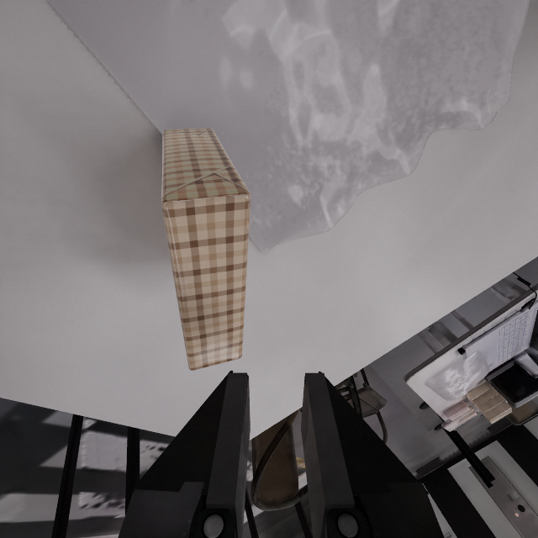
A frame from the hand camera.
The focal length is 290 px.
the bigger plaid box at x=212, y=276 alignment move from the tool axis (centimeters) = 2.6 left, 2.9 up
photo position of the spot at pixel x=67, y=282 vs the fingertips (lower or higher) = higher
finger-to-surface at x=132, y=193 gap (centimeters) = 16.5
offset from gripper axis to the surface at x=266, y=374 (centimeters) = 0.6 left, 21.3 down
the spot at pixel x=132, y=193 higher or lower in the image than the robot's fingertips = higher
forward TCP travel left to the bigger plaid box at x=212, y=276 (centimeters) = 3.9
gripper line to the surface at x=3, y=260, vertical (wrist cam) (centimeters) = 0.8 up
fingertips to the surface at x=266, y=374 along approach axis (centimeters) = 22.9
